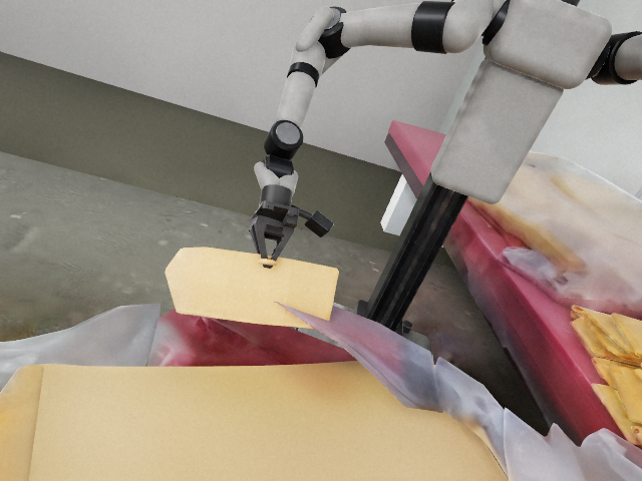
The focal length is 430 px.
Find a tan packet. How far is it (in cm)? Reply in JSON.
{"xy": [199, 271], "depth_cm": 70.7}
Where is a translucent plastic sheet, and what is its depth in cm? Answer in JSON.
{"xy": [554, 453], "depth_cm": 66.8}
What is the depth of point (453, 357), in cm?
181.2
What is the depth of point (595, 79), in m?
0.89
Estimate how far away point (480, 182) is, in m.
0.98
